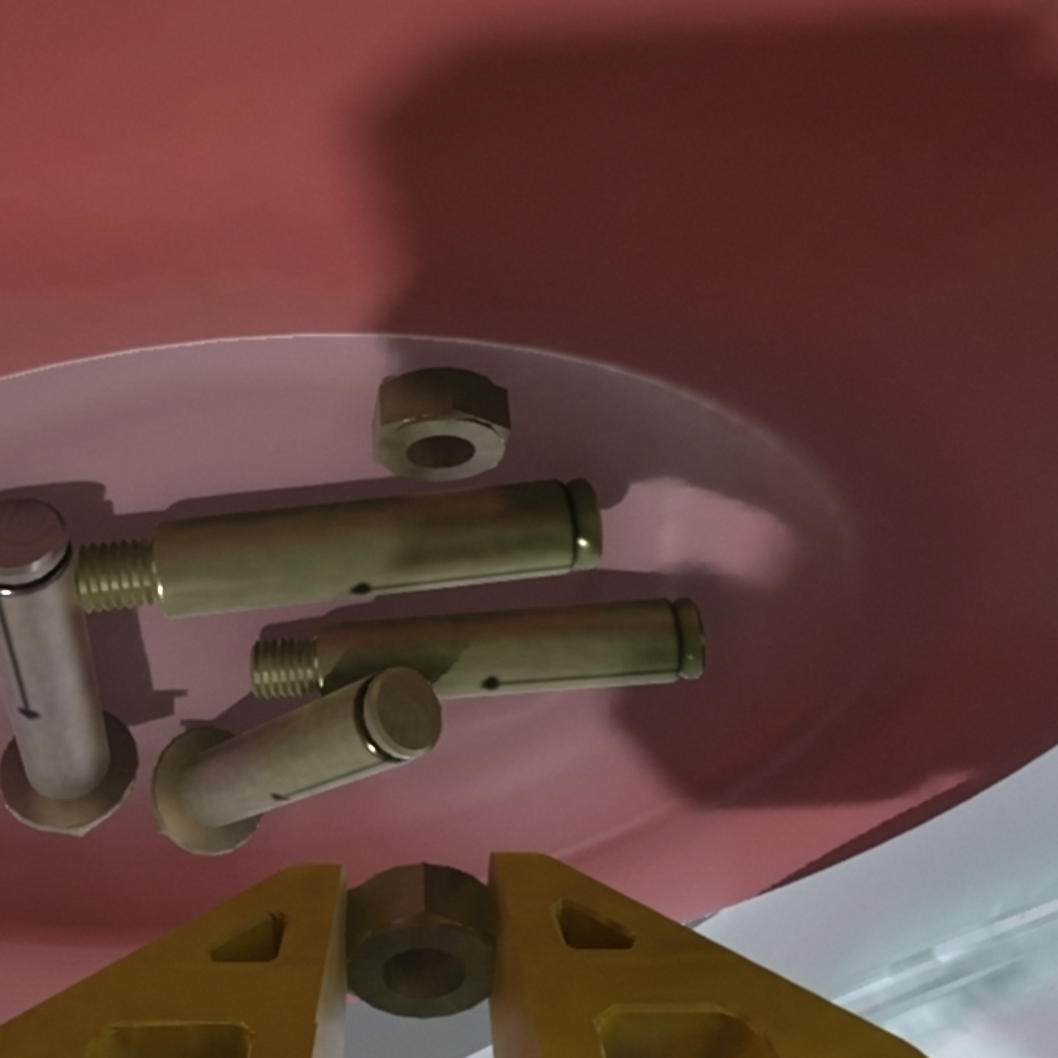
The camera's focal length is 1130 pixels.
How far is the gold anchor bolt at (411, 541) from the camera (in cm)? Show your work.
Physical span ≈ 6.0 cm
Endpoints: (74, 579), (602, 521)
Span in pixels = √((602 - 74)² + (579 - 521)²) = 531 px
Depth = focal length × physical span / span in pixels = 1130 × 6.0 / 531 = 12.8 cm
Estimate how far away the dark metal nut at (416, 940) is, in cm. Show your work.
Physical span ≈ 1.3 cm
Endpoints: (345, 940), (495, 940)
Span in pixels = 495 - 345 = 150 px
Depth = focal length × physical span / span in pixels = 1130 × 1.3 / 150 = 9.8 cm
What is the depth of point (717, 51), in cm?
6.4
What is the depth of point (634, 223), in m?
0.076
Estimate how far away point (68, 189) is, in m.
0.067
